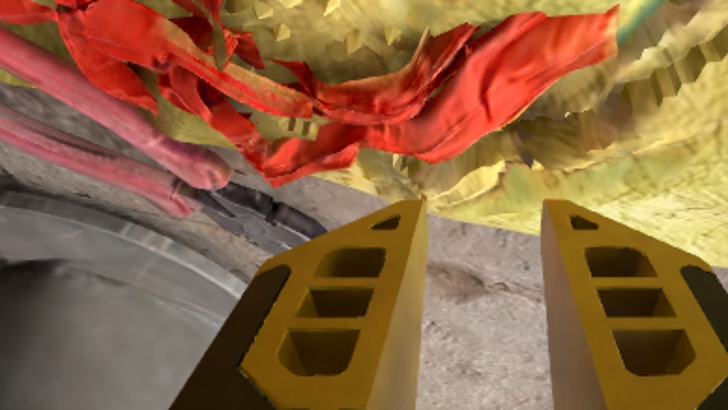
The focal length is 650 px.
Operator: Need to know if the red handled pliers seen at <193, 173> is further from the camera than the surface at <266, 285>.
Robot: yes
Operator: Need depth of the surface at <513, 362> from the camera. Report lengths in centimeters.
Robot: approximately 39.2 cm
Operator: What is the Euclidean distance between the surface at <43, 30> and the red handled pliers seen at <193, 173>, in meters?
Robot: approximately 0.073 m
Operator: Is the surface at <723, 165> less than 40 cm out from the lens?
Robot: yes
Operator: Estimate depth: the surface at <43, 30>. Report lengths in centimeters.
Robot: approximately 25.7 cm
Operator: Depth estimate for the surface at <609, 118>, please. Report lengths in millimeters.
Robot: approximately 192 mm
